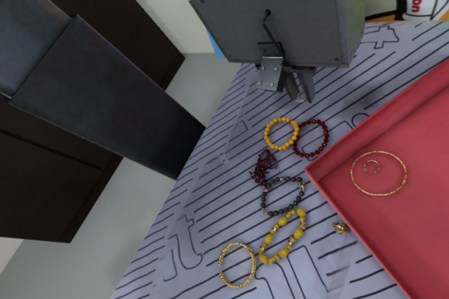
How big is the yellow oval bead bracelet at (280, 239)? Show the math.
Physical size ~ 9.0 cm
Edges: (263, 262), (303, 210)
Size in the image = sqrt((303 - 263)**2 + (262 - 210)**2) = 66 px
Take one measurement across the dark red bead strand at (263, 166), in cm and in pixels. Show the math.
Physical size ~ 5.5 cm
Edges: (255, 182), (271, 153)
Size in the image = sqrt((271 - 255)**2 + (182 - 153)**2) = 33 px
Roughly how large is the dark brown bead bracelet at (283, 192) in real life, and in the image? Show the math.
Physical size ~ 5.4 cm
Edges: (283, 176), (283, 213)
Size in the image = 213 - 176 = 37 px
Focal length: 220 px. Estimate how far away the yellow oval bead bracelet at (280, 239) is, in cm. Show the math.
Depth = focal length * physical size / size in the image = 220 * 9.0 / 66 = 30.0 cm
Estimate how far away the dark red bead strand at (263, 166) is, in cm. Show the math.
Depth = focal length * physical size / size in the image = 220 * 5.5 / 33 = 36.7 cm
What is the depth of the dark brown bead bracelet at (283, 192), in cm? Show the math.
Depth = focal length * physical size / size in the image = 220 * 5.4 / 37 = 32.1 cm
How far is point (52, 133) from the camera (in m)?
1.134
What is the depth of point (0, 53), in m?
0.277
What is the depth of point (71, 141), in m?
1.205
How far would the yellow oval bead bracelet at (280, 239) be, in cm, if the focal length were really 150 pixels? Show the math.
Depth = focal length * physical size / size in the image = 150 * 9.0 / 66 = 20.5 cm
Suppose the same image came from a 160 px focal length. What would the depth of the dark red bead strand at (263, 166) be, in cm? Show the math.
Depth = focal length * physical size / size in the image = 160 * 5.5 / 33 = 26.7 cm
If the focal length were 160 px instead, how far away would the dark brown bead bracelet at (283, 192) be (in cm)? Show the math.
Depth = focal length * physical size / size in the image = 160 * 5.4 / 37 = 23.4 cm
